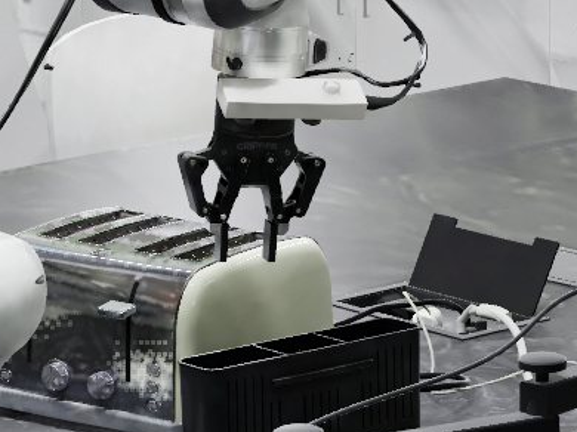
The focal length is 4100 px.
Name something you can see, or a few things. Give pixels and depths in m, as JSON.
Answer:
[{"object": "dark outlet cover lid", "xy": [480, 277], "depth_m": 4.507}]

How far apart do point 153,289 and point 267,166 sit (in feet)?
0.728

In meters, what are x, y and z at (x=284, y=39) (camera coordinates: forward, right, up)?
(3.744, -0.003, 0.161)

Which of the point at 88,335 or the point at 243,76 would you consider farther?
the point at 88,335

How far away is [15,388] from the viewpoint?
4.059 metres

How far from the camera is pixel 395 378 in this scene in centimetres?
394.6

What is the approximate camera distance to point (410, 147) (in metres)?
5.306

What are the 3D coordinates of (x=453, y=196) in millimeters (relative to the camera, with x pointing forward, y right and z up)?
(5026, 202, 24)

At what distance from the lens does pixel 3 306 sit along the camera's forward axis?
330.1cm

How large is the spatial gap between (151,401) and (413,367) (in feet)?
0.837

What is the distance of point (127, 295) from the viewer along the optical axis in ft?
13.003

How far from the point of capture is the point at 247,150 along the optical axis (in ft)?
12.448

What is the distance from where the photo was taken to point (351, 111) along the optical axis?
372.1 centimetres

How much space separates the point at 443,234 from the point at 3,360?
1287 millimetres

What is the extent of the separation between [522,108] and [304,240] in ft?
4.964

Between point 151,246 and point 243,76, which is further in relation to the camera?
point 151,246

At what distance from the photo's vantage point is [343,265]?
4.681 m
